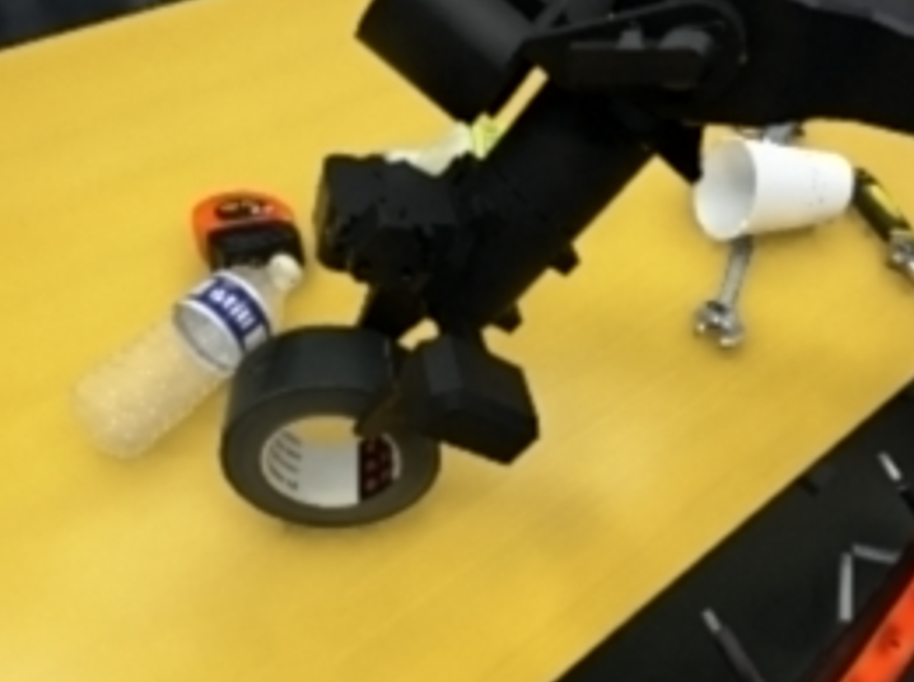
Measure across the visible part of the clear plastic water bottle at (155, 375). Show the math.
Actual size ≈ 18.7 cm
Edge pixels: (84, 436), (283, 267)
Apparent size = √((283 - 84)² + (436 - 267)²) = 261 px
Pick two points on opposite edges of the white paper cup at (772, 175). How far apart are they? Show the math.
Actual size ≈ 7.0 cm
Edge pixels: (772, 143), (772, 230)
Apparent size = 230 - 143 = 87 px
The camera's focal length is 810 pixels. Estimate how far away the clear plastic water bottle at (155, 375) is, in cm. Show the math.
Depth = focal length · actual size / apparent size = 810 · 18.7 / 261 = 58.0 cm
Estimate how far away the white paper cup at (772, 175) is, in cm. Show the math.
Depth = focal length · actual size / apparent size = 810 · 7.0 / 87 = 65.2 cm
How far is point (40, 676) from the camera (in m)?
0.45
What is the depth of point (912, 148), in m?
0.83
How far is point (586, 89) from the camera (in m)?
0.30
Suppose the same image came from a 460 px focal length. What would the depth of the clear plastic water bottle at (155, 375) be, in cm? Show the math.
Depth = focal length · actual size / apparent size = 460 · 18.7 / 261 = 33.0 cm
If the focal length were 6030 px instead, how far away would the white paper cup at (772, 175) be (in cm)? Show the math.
Depth = focal length · actual size / apparent size = 6030 · 7.0 / 87 = 485.2 cm
